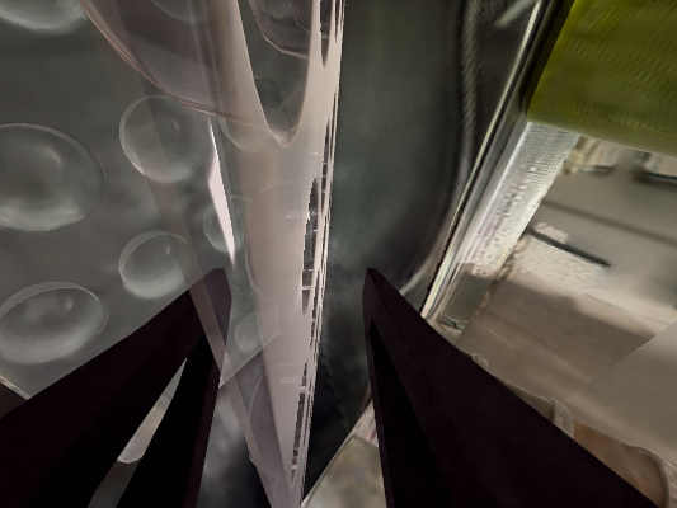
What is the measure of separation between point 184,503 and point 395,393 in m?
0.054

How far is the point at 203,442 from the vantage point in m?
0.073

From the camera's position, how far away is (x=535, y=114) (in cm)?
19.1

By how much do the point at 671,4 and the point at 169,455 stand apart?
0.791 feet

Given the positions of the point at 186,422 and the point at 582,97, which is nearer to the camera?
the point at 186,422

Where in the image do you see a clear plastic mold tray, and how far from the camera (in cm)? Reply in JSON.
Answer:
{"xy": [200, 109], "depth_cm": 1.8}

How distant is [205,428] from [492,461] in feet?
0.222

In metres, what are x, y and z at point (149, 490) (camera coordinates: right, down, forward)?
(-0.043, 0.053, 0.063)

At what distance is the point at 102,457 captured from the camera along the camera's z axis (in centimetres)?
3.8

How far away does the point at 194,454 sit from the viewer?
0.068 metres

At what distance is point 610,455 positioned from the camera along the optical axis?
10.73 inches

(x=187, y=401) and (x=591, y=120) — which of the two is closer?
(x=187, y=401)

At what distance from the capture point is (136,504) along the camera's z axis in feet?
0.201

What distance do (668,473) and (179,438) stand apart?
37.9 cm

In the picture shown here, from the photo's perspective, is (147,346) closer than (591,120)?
Yes

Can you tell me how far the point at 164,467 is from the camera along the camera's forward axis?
6.5cm

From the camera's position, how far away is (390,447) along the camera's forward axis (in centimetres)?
7.1

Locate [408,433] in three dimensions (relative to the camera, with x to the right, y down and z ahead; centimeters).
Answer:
(1.6, 4.3, 7.3)
